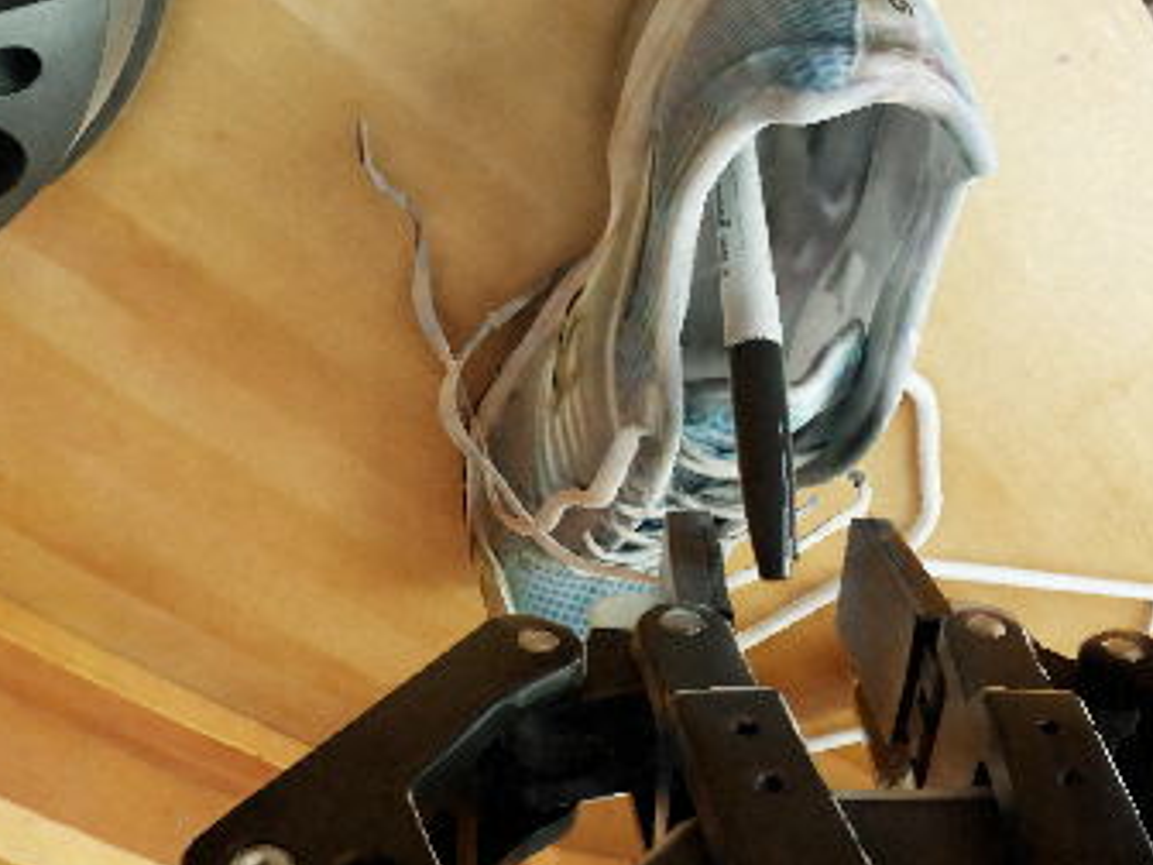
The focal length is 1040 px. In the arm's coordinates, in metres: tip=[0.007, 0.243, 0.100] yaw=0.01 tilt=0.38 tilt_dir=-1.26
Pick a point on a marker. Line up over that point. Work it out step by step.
Marker: pixel (760, 296)
Spot straight below the gripper: (685, 307)
Offset right in the picture ~ 0.012 m
Offset up in the picture ~ 0.012 m
Picture right, in the arm's axes = (cos(yaw), sin(yaw)) = (cos(0.01), sin(0.01)) = (1.000, 0.010)
Picture up, in the arm's axes = (-sin(yaw), cos(yaw)) = (-0.010, 1.000)
Move = offset right * picture right + offset up * picture up = 0.012 * (1.000, 0.010) + 0.012 * (-0.010, 1.000) = (0.012, 0.012) m
New position = tip + move = (0.007, 0.243) + (0.012, 0.012) = (0.019, 0.255) m
Length of the move = sqrt(0.012**2 + 0.012**2) = 0.017 m
Lined up already (within 0.02 m)? 0.017 < 0.02, so yes
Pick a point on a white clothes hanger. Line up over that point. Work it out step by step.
White clothes hanger: pixel (1041, 578)
Spot straight below the gripper: (685, 307)
Offset right in the picture ~ 0.199 m
Offset up in the picture ~ -0.189 m
Picture right, in the arm's axes = (cos(yaw), sin(yaw)) = (cos(0.01), sin(0.01)) = (1.000, 0.010)
Picture up, in the arm's axes = (-sin(yaw), cos(yaw)) = (-0.010, 1.000)
Move = offset right * picture right + offset up * picture up = 0.199 * (1.000, 0.010) + (-0.189) * (-0.010, 1.000) = (0.201, -0.187) m
New position = tip + move = (0.007, 0.243) + (0.201, -0.187) = (0.208, 0.056) m
Length of the move = sqrt(0.201**2 + (-0.187)**2) = 0.275 m
Lined up already (within 0.02 m)? 0.275 >= 0.02, so no
